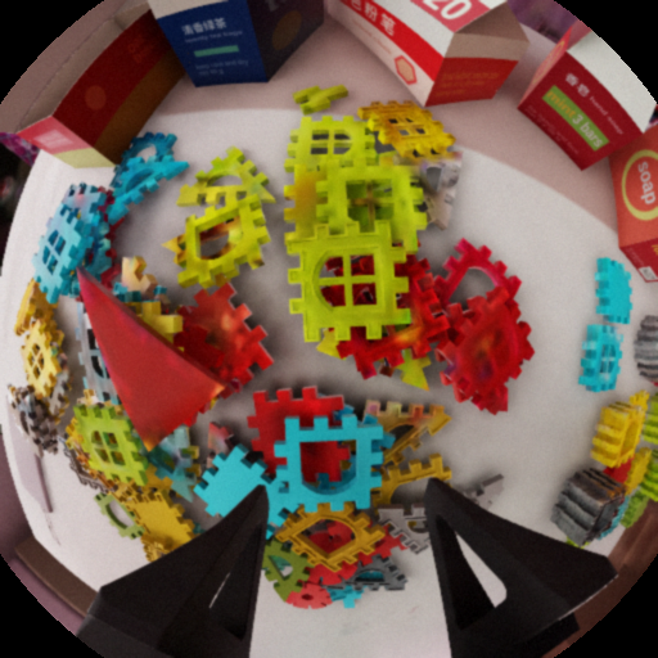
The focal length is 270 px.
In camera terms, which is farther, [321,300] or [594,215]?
[594,215]

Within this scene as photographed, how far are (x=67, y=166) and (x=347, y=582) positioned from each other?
0.44 m

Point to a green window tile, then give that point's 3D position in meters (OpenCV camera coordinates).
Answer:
[133, 460], at (-0.111, 0.075, 0.116)

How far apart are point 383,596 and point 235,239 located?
0.970ft

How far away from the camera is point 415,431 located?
14.0cm

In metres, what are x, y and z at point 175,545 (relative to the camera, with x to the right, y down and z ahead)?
(-0.104, 0.146, 0.124)

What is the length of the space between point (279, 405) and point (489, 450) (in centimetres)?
13.8

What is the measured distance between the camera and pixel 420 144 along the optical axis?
127mm

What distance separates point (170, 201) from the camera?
0.15m

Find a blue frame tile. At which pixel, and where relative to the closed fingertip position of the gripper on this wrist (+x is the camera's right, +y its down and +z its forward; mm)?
(311, 497), offset (-16, 17, 22)

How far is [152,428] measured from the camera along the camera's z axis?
0.09 meters

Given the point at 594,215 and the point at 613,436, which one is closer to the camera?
the point at 613,436

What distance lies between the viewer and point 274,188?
14.7 centimetres

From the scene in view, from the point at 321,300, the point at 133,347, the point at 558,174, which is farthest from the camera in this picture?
the point at 558,174

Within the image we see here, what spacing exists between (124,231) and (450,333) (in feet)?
0.72

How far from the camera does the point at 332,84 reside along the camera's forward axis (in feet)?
0.47

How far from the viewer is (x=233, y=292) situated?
0.419 feet

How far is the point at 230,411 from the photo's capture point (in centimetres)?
14.9

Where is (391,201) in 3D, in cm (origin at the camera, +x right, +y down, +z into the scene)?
(2.9, -6.0, 11.6)
